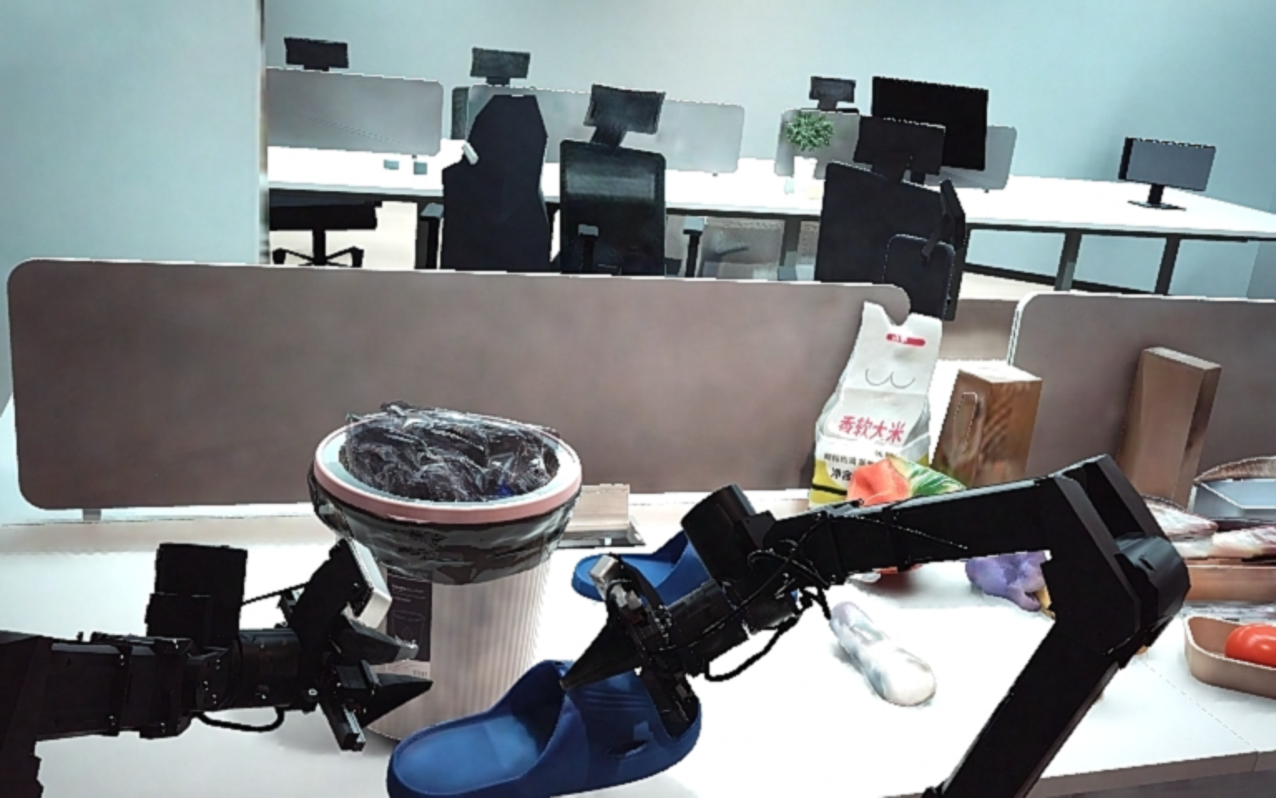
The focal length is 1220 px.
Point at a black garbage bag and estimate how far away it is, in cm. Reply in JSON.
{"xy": [507, 541], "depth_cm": 108.5}
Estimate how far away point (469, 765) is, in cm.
98.3
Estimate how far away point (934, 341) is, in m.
1.75
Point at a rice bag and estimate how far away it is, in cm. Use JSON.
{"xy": [883, 386], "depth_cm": 173.8}
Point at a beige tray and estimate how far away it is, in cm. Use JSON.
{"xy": [1263, 680], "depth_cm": 140.7}
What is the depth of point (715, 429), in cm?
176.2
